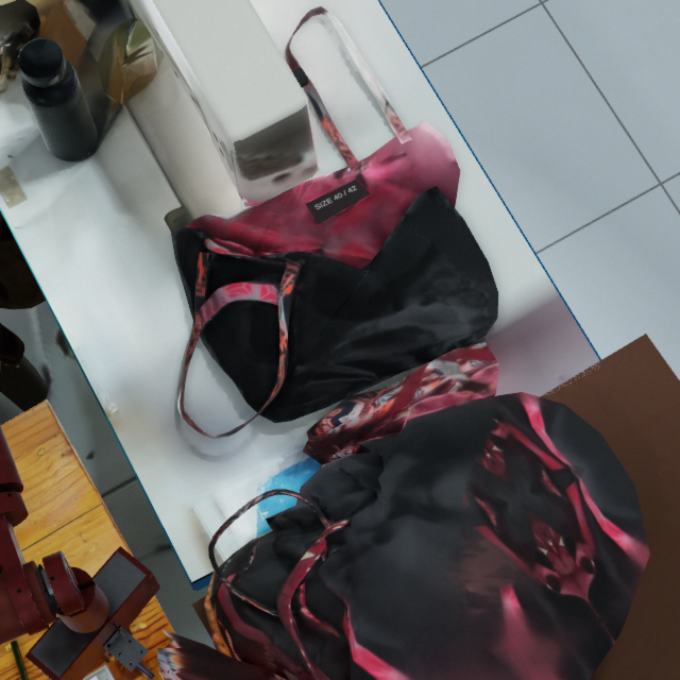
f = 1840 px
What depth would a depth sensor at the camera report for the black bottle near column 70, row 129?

It's about 2.3 m away.

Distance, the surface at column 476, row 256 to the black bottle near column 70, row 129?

The distance is about 0.5 m.

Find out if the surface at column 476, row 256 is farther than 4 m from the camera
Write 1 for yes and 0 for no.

0

